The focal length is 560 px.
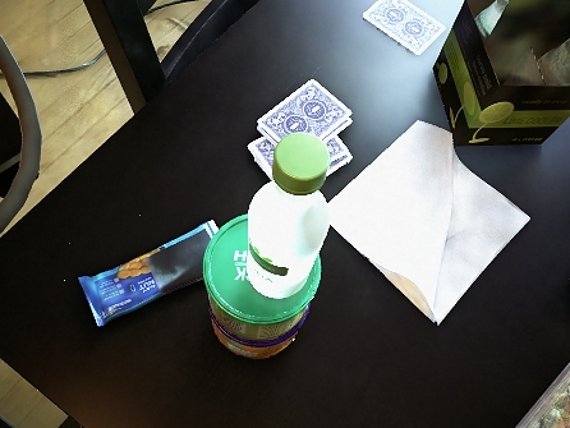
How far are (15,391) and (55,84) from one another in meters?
0.785

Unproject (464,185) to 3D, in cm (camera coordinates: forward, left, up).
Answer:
(59.0, -19.1, 3.0)

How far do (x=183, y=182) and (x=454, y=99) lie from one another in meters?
0.310

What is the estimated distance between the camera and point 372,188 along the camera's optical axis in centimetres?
58.9

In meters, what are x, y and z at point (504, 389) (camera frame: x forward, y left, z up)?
(0.512, -0.204, -0.163)

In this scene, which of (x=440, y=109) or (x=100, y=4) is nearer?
(x=100, y=4)

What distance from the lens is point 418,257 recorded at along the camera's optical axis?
0.541 metres

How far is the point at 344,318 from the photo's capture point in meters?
0.528

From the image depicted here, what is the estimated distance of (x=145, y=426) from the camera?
0.474 meters

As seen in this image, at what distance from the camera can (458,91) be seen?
0.606 metres

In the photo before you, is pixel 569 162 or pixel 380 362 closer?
pixel 380 362

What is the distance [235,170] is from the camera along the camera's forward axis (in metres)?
0.586

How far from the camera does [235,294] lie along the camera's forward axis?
39.9 cm

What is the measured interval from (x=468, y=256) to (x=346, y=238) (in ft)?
0.414

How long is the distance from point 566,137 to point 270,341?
1.427 ft

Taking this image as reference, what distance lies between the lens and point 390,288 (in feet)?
1.787

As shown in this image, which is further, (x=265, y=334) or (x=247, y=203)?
(x=247, y=203)
